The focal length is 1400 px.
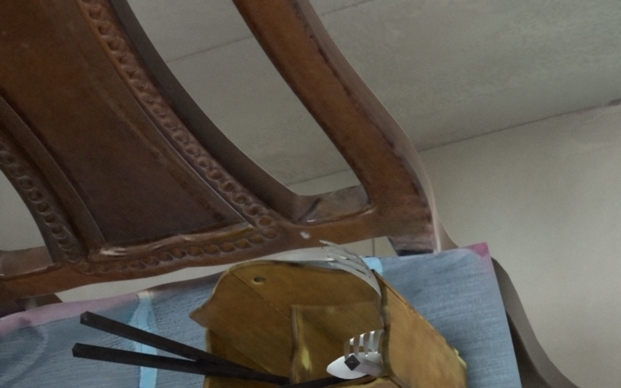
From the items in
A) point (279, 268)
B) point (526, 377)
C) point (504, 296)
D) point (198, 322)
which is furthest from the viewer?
point (526, 377)

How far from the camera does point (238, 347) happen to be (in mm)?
1007

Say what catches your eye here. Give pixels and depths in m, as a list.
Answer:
- black chopstick (197, 355): 0.947 m
- metal fork (373, 341): 0.850 m

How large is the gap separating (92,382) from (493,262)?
349 mm

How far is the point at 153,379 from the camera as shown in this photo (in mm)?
1161

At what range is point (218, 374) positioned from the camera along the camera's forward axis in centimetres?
95.9

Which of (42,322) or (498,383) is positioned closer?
(498,383)

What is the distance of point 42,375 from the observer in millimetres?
1189

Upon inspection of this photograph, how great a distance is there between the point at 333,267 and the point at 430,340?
14.8 cm

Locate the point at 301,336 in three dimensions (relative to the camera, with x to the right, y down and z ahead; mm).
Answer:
(-6, 97, 946)

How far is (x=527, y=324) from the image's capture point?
121.2 cm

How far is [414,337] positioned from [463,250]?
0.408ft

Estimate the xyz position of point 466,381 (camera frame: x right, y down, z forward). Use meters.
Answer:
(0.114, 0.137, 1.021)

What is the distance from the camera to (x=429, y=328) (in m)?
0.978

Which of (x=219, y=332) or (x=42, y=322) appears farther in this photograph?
(x=42, y=322)

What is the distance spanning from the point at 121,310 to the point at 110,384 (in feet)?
0.203

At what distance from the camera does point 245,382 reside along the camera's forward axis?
1.003m

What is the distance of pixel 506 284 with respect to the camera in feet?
3.792
